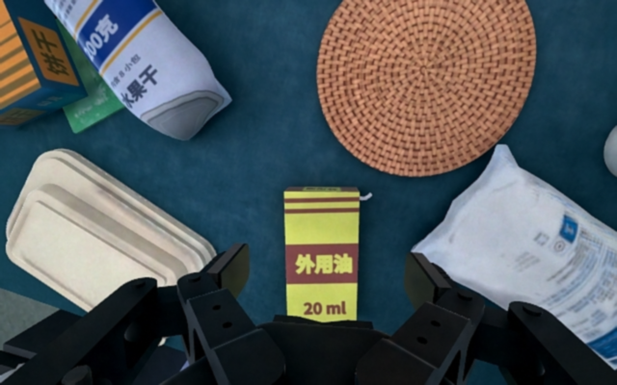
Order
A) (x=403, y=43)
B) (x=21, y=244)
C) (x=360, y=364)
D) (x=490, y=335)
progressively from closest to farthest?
(x=360, y=364), (x=490, y=335), (x=403, y=43), (x=21, y=244)

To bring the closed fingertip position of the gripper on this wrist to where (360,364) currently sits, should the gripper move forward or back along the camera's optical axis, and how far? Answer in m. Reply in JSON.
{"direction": "back", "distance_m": 0.094}

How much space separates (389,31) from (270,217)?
174mm

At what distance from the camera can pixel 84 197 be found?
0.229 m

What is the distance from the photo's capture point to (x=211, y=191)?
232mm

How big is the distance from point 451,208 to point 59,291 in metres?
0.348

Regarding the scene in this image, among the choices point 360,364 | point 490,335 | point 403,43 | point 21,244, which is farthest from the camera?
point 21,244

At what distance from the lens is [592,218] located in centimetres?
19.0

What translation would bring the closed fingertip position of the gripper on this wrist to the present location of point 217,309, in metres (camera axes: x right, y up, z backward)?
(-0.037, 0.003, 0.071)

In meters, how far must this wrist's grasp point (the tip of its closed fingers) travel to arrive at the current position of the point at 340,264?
0.064

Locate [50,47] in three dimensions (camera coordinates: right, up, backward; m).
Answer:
(-0.202, 0.113, -0.203)

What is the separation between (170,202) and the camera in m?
0.238

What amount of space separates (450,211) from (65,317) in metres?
0.472

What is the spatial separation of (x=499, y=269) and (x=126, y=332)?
0.232 m

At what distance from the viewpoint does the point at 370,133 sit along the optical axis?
204mm

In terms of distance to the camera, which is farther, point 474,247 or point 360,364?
point 474,247

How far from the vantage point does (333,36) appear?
19.6 cm

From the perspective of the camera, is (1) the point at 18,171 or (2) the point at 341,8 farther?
(1) the point at 18,171

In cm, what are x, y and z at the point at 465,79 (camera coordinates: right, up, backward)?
(11.5, 8.3, -19.1)

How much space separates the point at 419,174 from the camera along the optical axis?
0.207 m

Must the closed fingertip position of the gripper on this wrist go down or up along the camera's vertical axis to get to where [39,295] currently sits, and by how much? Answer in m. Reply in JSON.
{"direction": "down", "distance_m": 0.068}

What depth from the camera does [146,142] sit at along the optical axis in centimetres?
22.9

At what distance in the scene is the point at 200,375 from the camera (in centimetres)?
6.0

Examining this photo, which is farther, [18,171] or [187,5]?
[18,171]

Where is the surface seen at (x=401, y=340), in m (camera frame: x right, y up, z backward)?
(0.023, -0.037, -0.065)

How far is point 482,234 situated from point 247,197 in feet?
0.621

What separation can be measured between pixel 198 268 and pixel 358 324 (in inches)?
7.54
